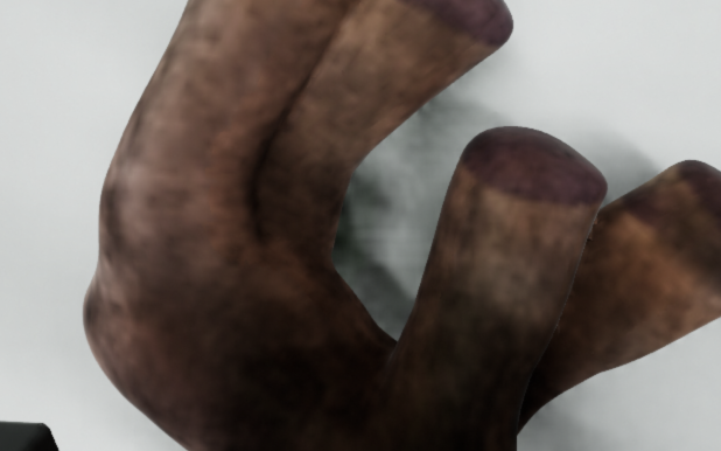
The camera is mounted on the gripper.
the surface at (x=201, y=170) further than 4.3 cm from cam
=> Yes
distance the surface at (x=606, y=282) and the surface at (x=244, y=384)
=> 8 cm
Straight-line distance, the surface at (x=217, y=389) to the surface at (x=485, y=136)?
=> 7 cm
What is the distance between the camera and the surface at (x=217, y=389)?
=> 11 cm
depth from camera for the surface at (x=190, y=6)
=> 10 cm
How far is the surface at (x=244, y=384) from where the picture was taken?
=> 11 cm
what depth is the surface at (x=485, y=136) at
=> 12 cm
